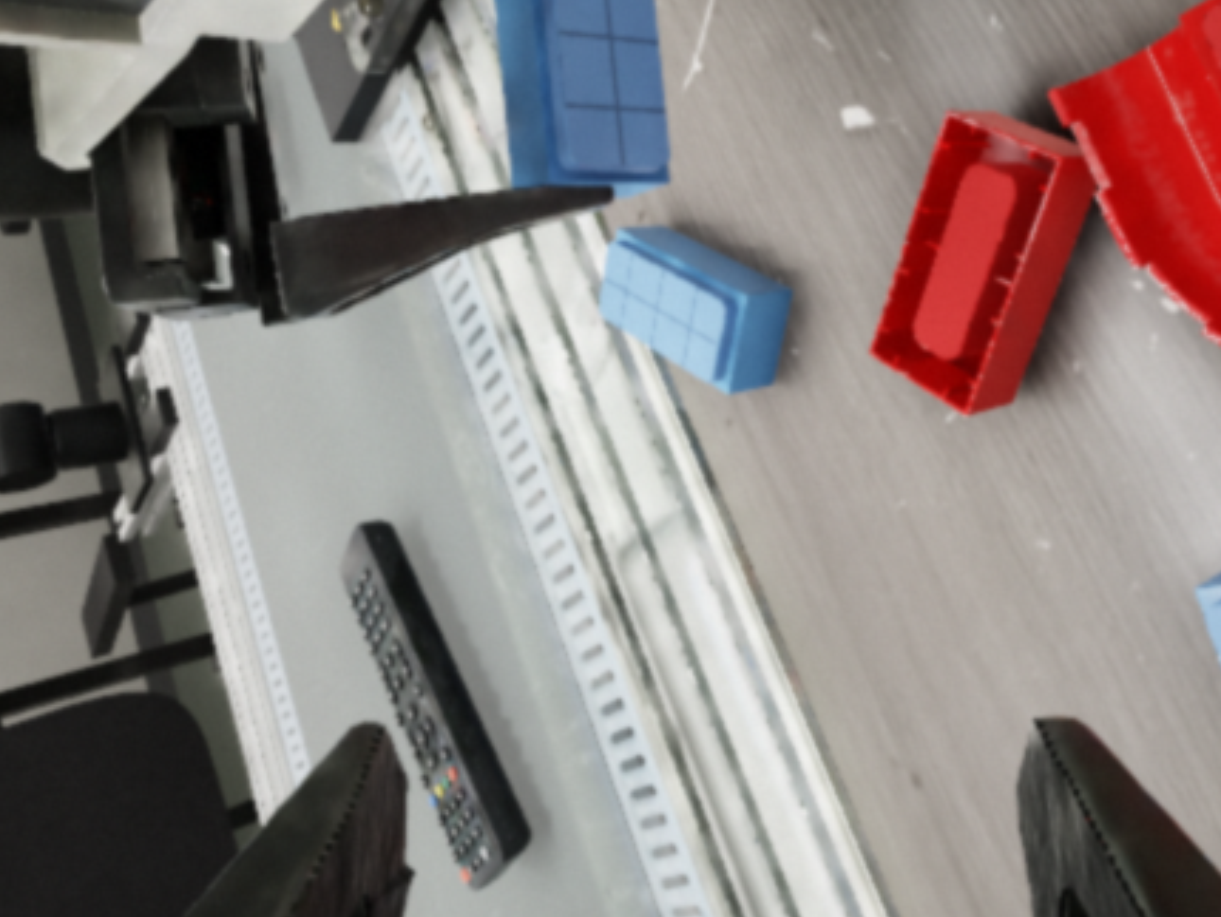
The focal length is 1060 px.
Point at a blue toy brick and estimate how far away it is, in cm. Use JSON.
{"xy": [651, 302], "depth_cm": 33.1}
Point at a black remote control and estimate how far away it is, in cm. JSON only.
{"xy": [447, 705], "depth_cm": 47.7}
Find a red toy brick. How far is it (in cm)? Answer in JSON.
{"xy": [986, 208], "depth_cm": 24.0}
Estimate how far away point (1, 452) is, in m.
0.849
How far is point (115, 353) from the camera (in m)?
0.916
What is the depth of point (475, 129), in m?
0.443
